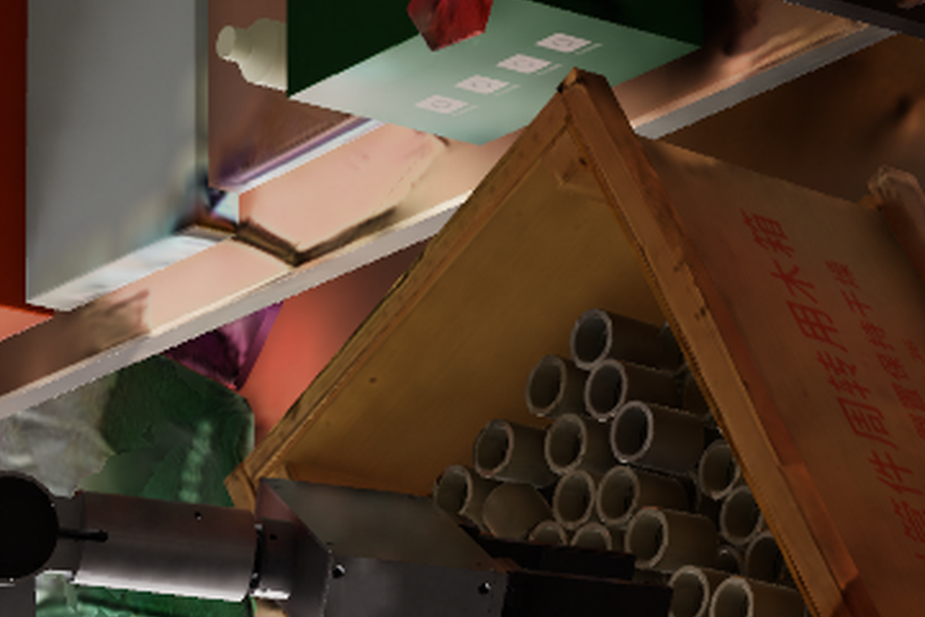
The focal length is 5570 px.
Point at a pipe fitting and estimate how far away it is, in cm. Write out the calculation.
Pixel: (669, 453)
Opposite edges: (611, 426), (703, 449)
Size in pixels = √((703 - 611)² + (449 - 426)²) = 95 px
Actual size ≈ 4.8 cm
Distance from the camera = focal length · actual size / size in pixels = 5570 · 4.8 / 95 = 281.4 cm
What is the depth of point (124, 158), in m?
3.222
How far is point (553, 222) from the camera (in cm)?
282.0
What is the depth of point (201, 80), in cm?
317.5
